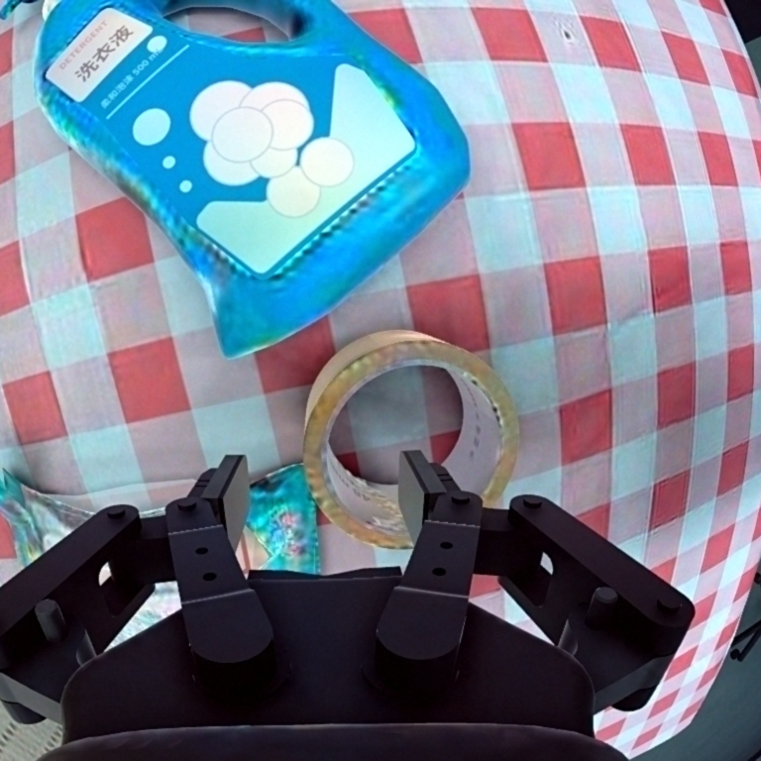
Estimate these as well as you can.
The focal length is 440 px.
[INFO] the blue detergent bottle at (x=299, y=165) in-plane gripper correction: Left: 0.9 centimetres, up: 11.5 centimetres.
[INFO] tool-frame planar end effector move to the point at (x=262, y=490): Left: 3.1 centimetres, down: 3.5 centimetres.
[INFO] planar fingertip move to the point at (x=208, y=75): Left: 4.8 centimetres, up: 16.0 centimetres.
